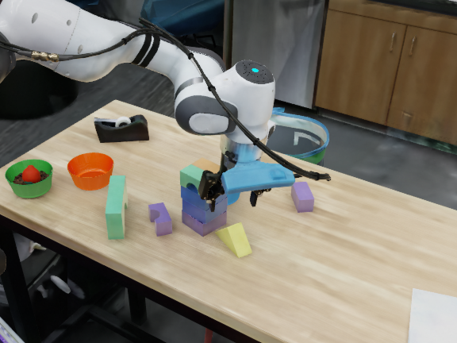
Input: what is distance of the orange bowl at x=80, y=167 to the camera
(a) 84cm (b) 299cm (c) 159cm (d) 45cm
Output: c
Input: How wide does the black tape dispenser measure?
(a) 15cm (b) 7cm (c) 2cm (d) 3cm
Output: b
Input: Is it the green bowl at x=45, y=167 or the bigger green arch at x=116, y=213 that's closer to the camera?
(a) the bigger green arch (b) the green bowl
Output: a
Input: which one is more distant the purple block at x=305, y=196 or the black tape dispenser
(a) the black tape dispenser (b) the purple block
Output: a
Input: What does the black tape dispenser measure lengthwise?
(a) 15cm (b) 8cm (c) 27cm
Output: a
